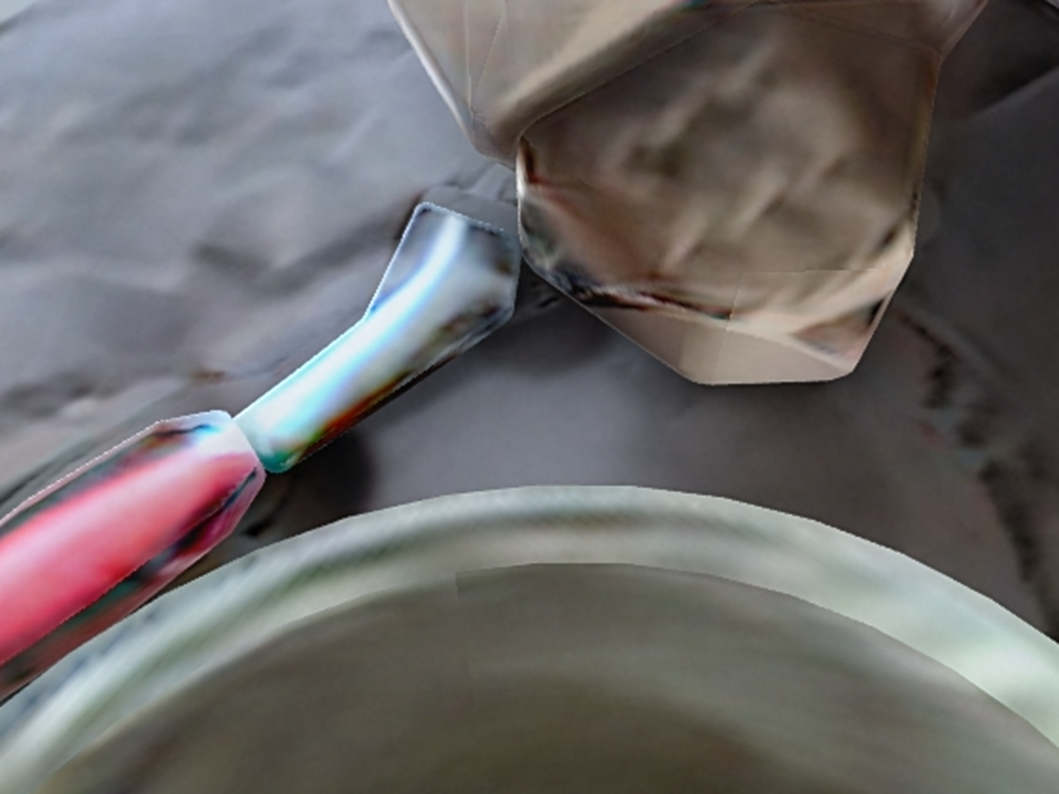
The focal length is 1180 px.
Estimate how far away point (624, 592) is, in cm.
9.3
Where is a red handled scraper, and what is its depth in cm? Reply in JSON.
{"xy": [38, 556], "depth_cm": 19.9}
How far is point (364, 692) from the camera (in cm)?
10.4
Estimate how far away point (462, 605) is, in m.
0.093
